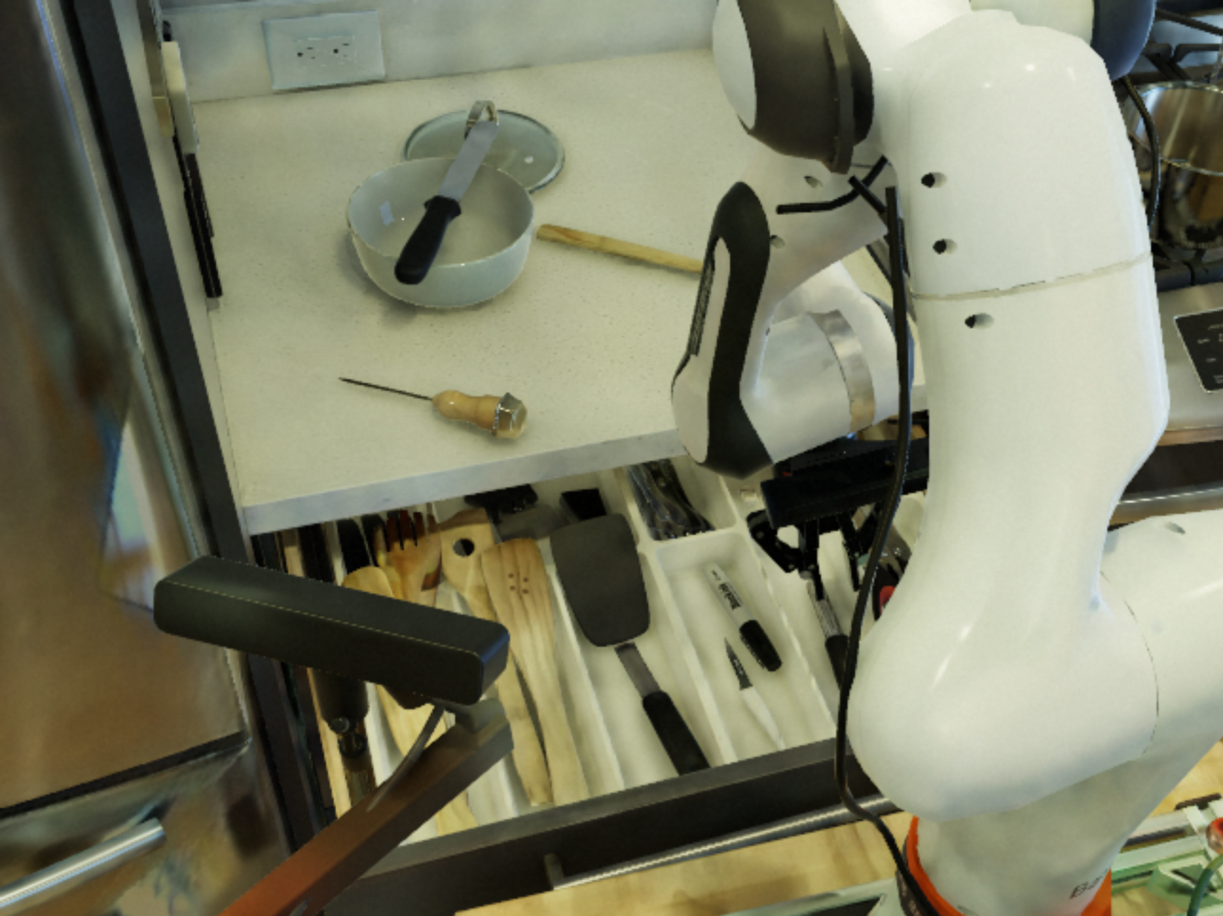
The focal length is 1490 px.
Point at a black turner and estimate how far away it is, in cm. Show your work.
Location: (605, 613)
Endpoints: (584, 519), (653, 728)
Size in pixels = sqrt((653 - 584)^2 + (728 - 519)^2) = 220 px
Real size: about 21.0 cm
Distance from the camera = focal length * real size / size in pixels = 1490 * 21.0 / 220 = 142.2 cm
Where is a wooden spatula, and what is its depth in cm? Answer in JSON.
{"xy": [512, 585], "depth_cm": 134.8}
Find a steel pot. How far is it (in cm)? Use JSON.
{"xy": [1218, 158], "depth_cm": 158.6}
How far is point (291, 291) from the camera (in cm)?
144.0
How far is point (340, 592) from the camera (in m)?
0.75
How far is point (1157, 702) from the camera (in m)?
0.70
